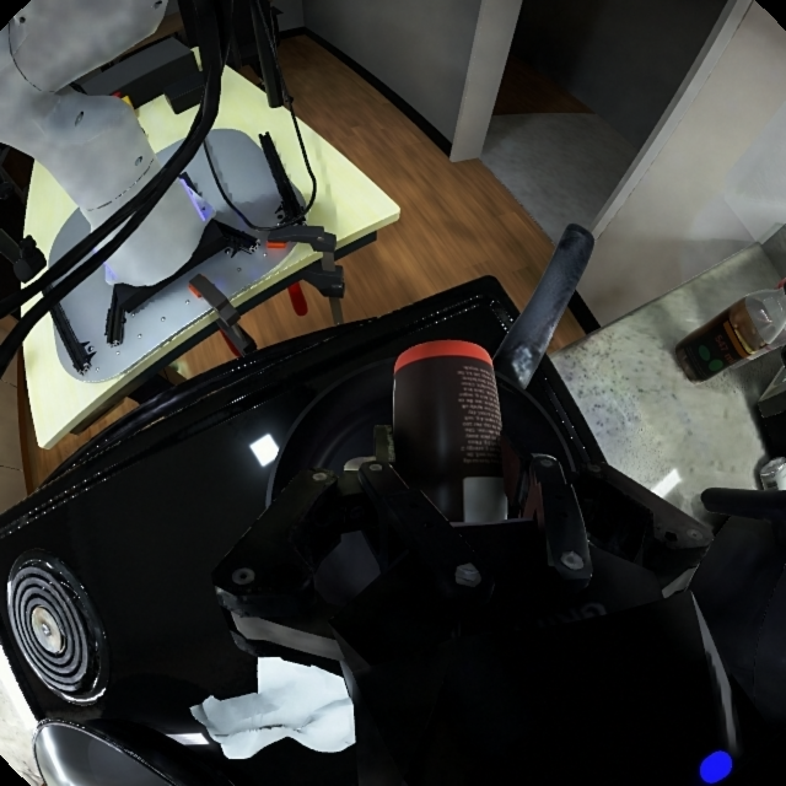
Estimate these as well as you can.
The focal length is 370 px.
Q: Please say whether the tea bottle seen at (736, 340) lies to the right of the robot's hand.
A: yep
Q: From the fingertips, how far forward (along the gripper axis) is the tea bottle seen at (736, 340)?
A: 13.0 centimeters
